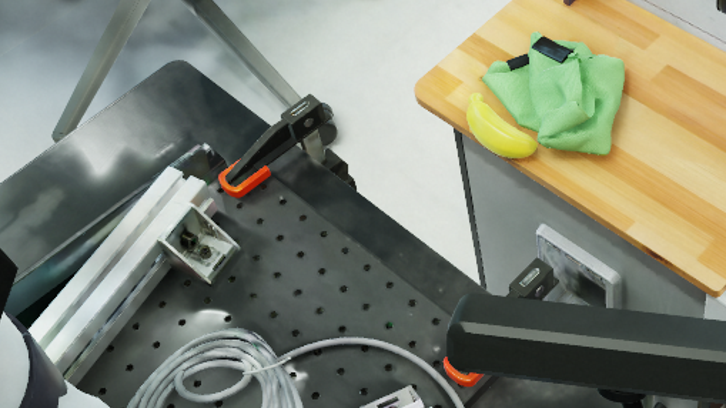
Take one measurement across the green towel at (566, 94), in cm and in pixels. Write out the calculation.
Actual size ~ 14.9 cm
Endpoints: (483, 76), (618, 106)
Size in pixels = sqrt((618 - 483)**2 + (106 - 76)**2) = 138 px
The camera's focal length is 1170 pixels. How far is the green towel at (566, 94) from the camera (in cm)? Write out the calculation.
Depth = focal length * actual size / size in pixels = 1170 * 14.9 / 138 = 126.3 cm
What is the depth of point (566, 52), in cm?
120.8
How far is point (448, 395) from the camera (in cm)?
84.8
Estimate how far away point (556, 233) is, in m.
1.236
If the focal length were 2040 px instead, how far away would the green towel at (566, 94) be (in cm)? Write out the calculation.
Depth = focal length * actual size / size in pixels = 2040 * 14.9 / 138 = 220.3 cm
